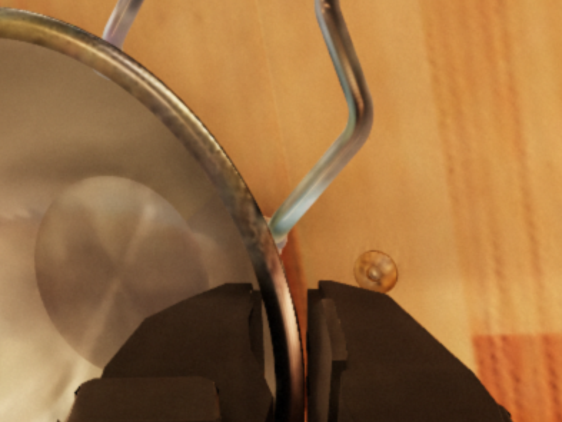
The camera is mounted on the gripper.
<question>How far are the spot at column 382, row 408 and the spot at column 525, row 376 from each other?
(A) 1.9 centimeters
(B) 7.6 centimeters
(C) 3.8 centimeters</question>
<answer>B</answer>
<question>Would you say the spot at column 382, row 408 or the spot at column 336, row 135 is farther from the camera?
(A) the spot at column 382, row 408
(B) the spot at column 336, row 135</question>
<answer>B</answer>
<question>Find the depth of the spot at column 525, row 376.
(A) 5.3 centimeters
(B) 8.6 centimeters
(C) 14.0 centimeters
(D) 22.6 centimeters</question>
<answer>C</answer>
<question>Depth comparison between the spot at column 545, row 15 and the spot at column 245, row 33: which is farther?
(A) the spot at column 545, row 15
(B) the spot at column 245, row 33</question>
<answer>B</answer>
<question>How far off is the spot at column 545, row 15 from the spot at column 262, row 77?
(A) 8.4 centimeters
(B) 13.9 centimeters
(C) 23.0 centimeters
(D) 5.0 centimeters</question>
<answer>D</answer>
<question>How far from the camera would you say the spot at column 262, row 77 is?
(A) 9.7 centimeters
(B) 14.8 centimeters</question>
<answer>B</answer>
